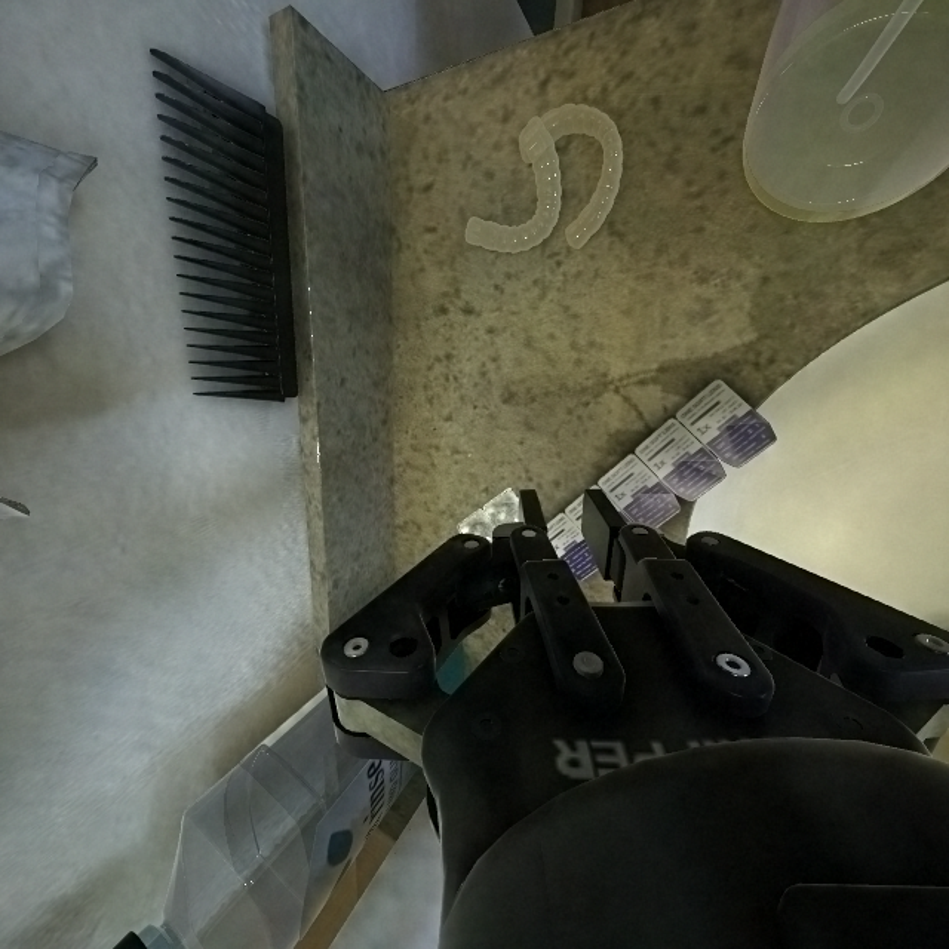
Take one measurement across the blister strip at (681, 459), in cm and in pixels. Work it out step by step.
True size ≈ 4.4 cm
Endpoints: (657, 430), (708, 490)
Size in pixels = √((708 - 657)² + (490 - 430)²) = 79 px
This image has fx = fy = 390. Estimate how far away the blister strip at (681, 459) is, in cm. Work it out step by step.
Distance = focal length · true size / size in pixels = 390 · 4.4 / 79 = 21.7 cm
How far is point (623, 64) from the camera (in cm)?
20.5
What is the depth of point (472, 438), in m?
0.295
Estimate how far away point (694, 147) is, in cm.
19.8
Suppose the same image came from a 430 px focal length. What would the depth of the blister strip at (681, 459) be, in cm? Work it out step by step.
Distance = focal length · true size / size in pixels = 430 · 4.4 / 79 = 23.9 cm
